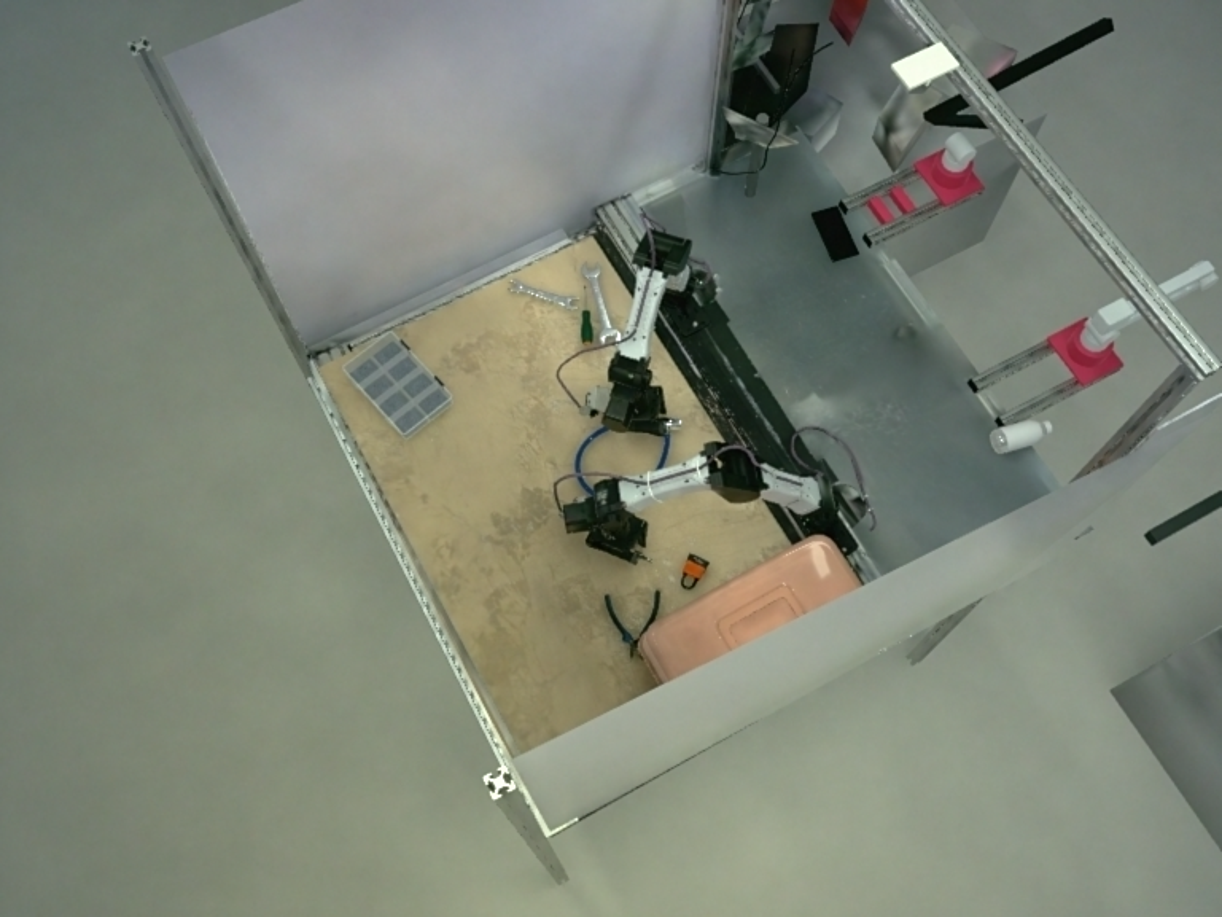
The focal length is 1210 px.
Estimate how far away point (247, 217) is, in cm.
227.9
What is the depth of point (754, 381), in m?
2.682
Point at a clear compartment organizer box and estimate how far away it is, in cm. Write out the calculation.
Location: (419, 403)
Edge pixels: (375, 405), (421, 363)
Apparent span = sqrt((421 - 375)**2 + (405 - 363)**2) = 62 px
True span ~ 13.9 cm
Distance from the camera = focal length * true span / apparent span = 1210 * 13.9 / 62 = 271.3 cm
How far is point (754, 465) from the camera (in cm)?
226.9
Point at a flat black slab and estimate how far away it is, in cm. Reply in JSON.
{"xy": [829, 218], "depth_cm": 283.2}
